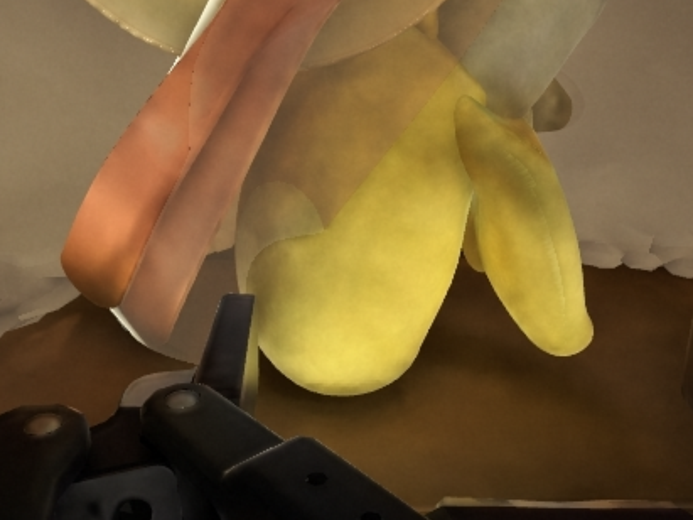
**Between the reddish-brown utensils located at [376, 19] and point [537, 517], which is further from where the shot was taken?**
reddish-brown utensils located at [376, 19]

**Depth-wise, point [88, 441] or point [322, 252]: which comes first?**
point [88, 441]

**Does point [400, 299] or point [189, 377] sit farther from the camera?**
point [400, 299]

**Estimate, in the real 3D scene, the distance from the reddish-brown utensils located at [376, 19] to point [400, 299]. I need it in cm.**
5.8

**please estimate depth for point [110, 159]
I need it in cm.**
16.4

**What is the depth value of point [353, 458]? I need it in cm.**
16.6

